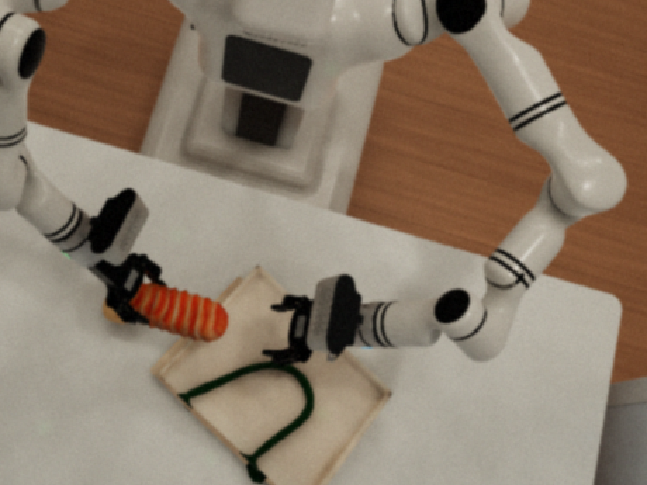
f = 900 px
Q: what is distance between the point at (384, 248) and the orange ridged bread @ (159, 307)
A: About 1.5 feet.
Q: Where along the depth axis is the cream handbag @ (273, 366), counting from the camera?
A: About 4.8 feet.
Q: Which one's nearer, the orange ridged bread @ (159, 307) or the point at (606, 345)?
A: The orange ridged bread @ (159, 307).
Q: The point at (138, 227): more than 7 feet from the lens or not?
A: No.
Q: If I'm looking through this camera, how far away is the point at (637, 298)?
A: About 8.0 feet.
